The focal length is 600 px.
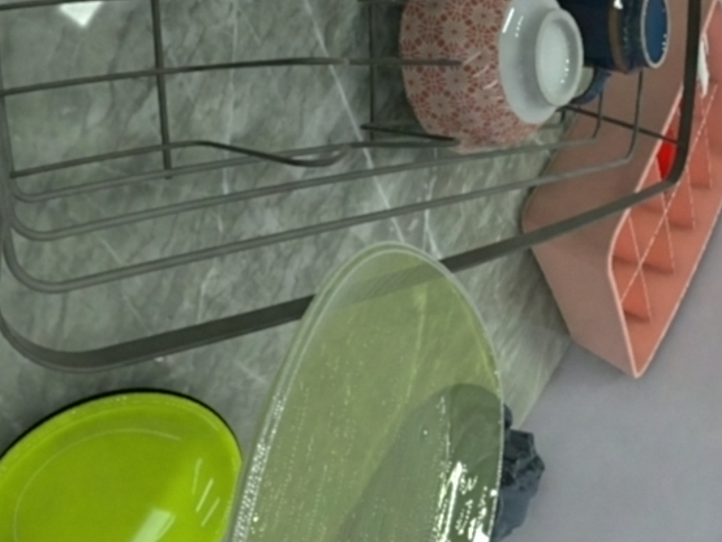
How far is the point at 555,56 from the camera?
11.28 inches

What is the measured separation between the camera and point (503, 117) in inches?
11.36

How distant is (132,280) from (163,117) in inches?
3.16

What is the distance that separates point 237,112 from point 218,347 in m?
0.12

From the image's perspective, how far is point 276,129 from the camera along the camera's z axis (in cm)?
28.1

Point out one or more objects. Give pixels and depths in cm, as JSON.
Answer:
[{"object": "black wire dish rack", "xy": [228, 325], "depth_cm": 15.7}]

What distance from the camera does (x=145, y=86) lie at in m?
0.23

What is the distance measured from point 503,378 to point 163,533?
1.078 feet

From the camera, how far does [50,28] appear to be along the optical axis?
0.19m

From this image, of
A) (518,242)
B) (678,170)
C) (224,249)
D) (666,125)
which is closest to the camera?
(224,249)

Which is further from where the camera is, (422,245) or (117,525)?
(422,245)

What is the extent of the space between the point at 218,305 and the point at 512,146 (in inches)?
9.71

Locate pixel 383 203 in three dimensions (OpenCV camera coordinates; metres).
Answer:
(0.014, -0.039, 0.346)

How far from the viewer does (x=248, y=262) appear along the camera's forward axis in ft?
0.97

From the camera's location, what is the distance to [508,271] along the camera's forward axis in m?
0.47

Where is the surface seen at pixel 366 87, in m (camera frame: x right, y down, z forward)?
(0.006, -0.098, 0.311)

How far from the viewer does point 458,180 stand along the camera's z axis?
0.39 meters

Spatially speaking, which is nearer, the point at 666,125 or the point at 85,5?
the point at 85,5
